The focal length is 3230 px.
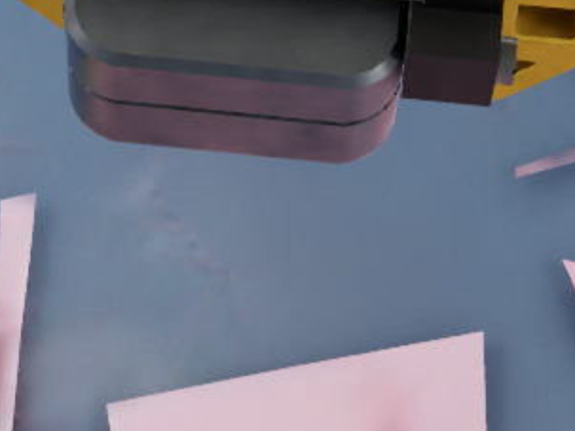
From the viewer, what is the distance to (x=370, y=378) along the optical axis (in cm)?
58.7

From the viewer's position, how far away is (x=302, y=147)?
15.98 inches

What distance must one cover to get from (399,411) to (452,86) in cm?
19.5

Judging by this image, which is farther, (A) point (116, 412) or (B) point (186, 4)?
(A) point (116, 412)

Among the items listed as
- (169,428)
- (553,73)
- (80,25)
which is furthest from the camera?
(169,428)

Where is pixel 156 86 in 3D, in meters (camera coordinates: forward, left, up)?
(0.394, 0.016, 0.016)

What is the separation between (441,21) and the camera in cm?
39.1

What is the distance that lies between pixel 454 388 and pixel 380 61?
203 mm

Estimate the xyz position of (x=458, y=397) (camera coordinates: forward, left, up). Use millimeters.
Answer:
(585, -31, -33)

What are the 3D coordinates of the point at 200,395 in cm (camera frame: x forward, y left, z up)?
(58.3, 1.6, -3.3)

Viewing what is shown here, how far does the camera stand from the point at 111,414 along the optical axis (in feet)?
1.90

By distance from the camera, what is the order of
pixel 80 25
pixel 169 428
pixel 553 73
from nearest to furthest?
pixel 80 25, pixel 553 73, pixel 169 428

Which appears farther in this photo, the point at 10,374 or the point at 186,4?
the point at 10,374

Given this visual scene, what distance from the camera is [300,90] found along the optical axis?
1.285 feet

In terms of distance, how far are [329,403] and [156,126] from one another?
186 mm

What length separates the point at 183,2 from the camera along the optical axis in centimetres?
39.3

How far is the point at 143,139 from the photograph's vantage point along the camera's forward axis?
1.339ft

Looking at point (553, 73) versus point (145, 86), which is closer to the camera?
point (145, 86)

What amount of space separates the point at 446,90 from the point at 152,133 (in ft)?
0.12

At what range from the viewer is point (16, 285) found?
59.5 cm

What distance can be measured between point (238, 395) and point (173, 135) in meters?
0.18

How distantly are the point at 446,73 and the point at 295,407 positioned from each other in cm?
19.8

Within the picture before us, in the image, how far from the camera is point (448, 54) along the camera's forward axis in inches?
15.31
